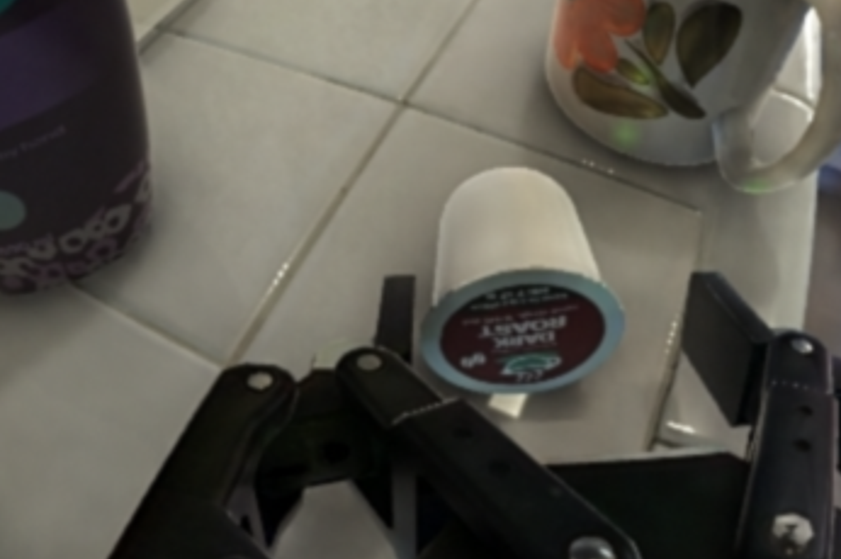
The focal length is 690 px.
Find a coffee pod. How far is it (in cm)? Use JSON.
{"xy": [497, 309], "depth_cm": 15.3}
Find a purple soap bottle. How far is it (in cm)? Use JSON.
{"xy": [6, 110], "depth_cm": 14.1}
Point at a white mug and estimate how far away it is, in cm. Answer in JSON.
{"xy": [674, 44], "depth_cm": 18.4}
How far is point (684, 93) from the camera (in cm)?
19.6
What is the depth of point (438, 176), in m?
0.222
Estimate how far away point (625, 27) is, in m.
0.189
